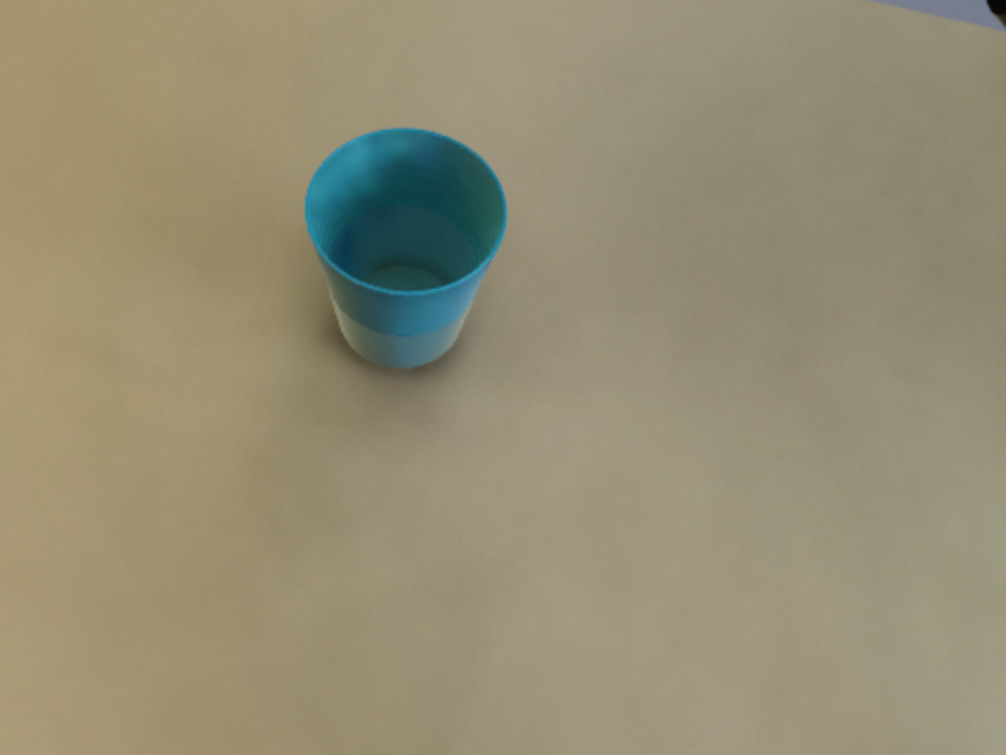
* **the blue cup at (390, 237) depth (from camera):** 16 inches
* **object width the blue cup at (390, 237):** 3 inches
